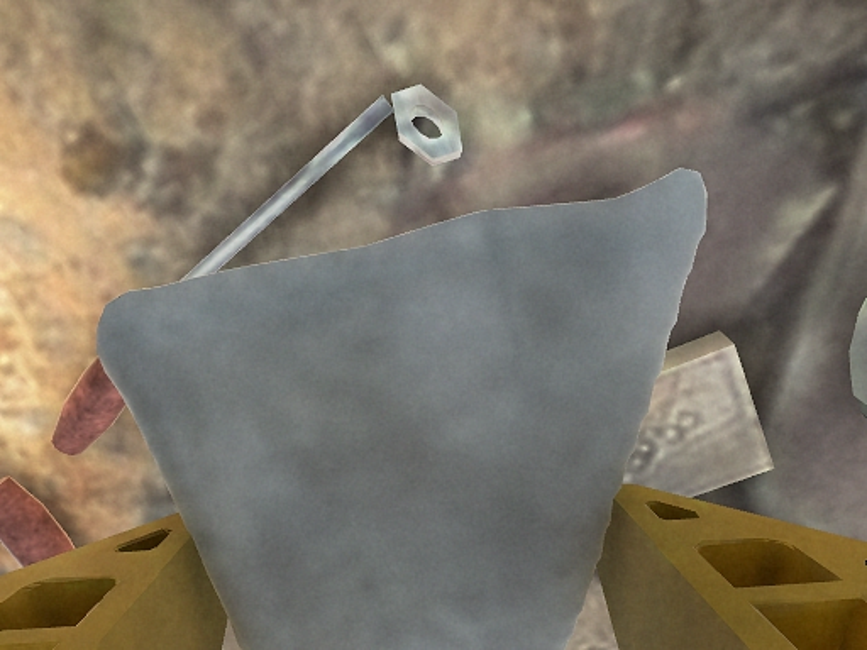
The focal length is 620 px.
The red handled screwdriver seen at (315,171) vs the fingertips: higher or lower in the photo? higher
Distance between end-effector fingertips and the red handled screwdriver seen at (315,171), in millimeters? 124
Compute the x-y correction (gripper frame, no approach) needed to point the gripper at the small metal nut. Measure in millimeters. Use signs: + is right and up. (6, 44)
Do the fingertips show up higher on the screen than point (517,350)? no
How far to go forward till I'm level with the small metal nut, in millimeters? 114
